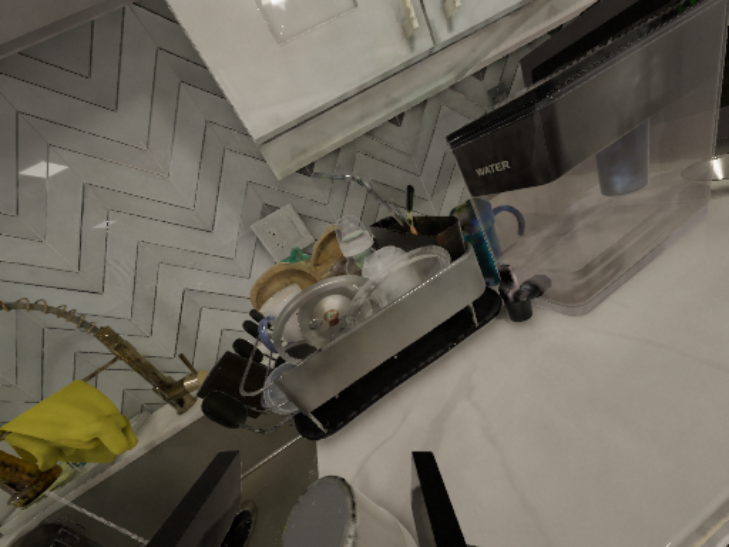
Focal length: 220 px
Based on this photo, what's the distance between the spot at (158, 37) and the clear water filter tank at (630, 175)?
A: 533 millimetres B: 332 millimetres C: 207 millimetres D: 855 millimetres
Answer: D
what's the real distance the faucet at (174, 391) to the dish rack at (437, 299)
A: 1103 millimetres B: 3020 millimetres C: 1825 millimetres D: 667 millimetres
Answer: D
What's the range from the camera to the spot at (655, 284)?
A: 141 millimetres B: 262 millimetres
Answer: B
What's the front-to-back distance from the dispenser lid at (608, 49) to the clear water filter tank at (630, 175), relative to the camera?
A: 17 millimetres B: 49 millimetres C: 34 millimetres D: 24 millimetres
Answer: B
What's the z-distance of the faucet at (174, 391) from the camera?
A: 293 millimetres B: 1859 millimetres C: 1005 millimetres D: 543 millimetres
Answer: D
